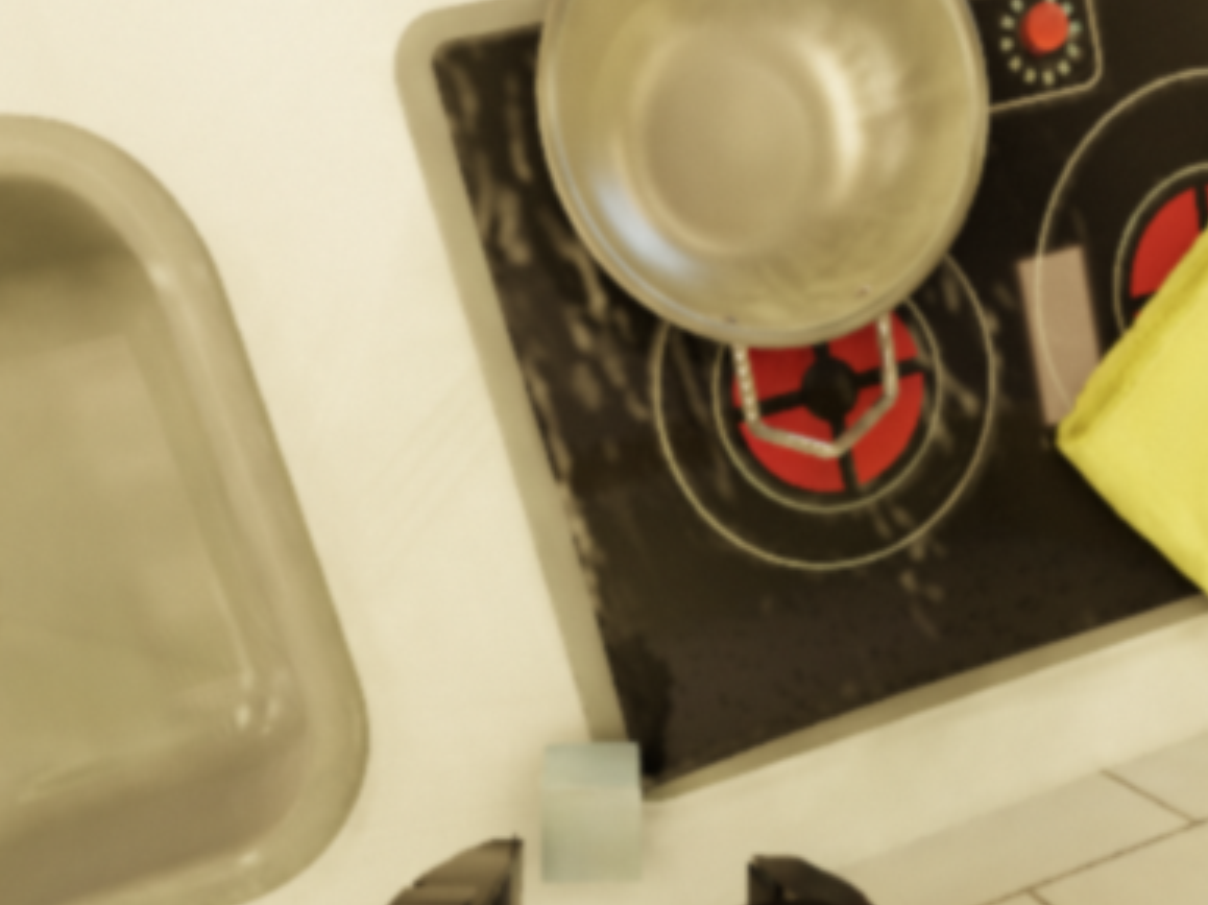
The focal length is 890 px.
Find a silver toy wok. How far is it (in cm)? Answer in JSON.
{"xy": [737, 45], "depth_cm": 20.9}
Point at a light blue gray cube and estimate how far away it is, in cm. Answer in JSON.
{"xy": [589, 812], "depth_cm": 20.2}
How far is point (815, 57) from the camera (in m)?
0.211
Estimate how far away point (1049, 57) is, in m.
0.225
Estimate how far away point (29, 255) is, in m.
0.225
